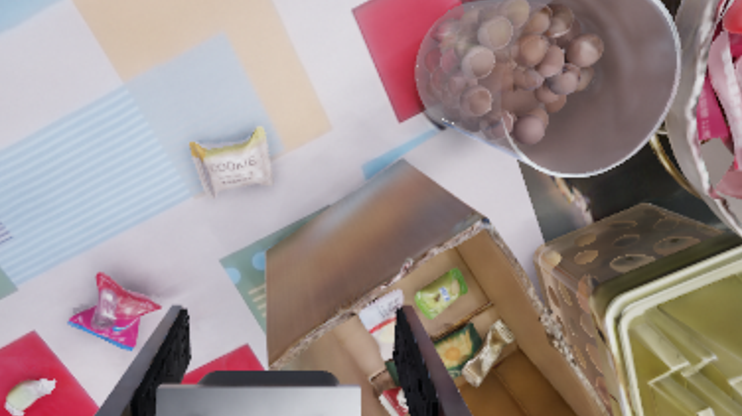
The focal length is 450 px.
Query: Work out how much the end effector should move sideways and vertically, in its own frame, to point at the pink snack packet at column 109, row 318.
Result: left 157mm / down 96mm
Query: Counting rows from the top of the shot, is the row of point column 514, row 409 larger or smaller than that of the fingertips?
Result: larger
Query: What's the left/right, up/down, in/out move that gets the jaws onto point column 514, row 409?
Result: right 187mm / down 190mm / forward 183mm
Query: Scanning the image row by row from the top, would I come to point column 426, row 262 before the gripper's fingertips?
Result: yes
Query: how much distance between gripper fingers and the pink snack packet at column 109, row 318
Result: 256mm
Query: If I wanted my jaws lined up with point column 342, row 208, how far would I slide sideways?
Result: right 34mm
